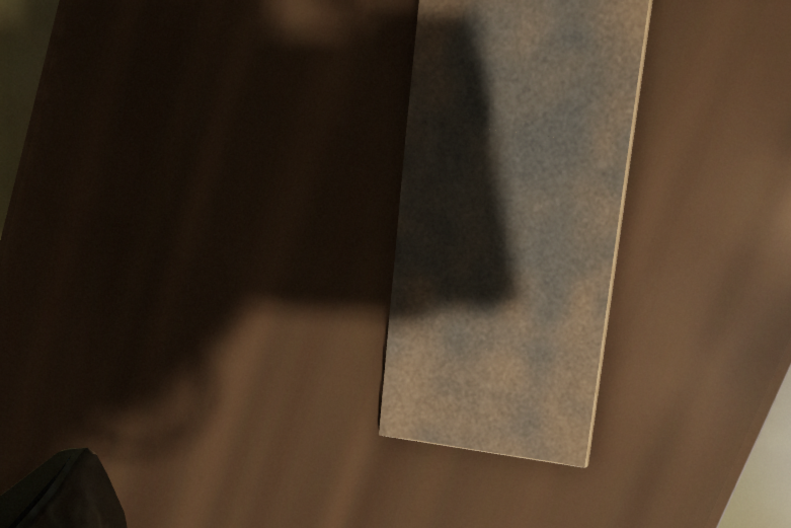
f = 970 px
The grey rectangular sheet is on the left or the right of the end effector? right
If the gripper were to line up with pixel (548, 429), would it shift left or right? right
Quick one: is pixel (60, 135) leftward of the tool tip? yes
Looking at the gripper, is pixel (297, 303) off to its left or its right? left
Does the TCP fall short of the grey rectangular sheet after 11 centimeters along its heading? yes
